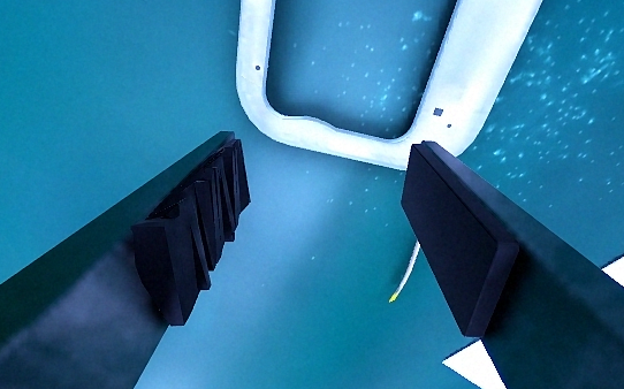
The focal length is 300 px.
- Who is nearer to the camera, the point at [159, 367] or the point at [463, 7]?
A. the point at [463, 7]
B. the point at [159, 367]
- A
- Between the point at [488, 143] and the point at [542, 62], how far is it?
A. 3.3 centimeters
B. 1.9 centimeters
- A
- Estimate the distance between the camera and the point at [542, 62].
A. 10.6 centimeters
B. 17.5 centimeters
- A
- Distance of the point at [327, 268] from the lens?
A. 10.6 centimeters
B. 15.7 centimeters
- B
